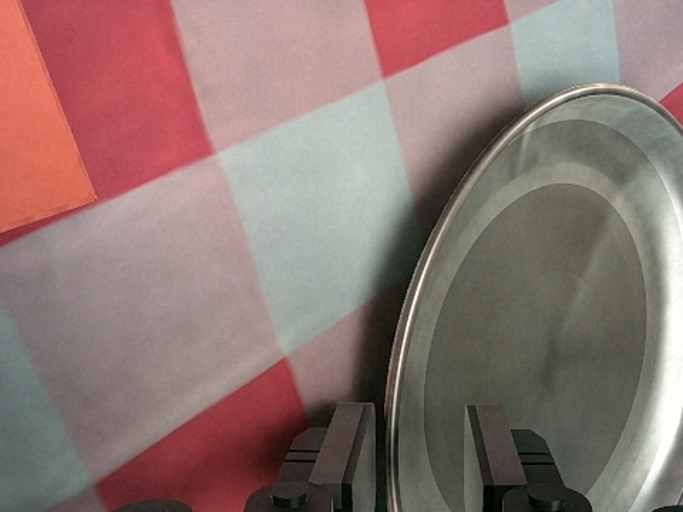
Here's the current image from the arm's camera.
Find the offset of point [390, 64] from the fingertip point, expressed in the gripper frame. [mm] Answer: Left 6mm, up 74mm, forward 23mm.
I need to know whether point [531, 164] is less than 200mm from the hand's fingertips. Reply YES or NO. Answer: YES.
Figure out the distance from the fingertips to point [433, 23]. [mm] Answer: About 89mm.
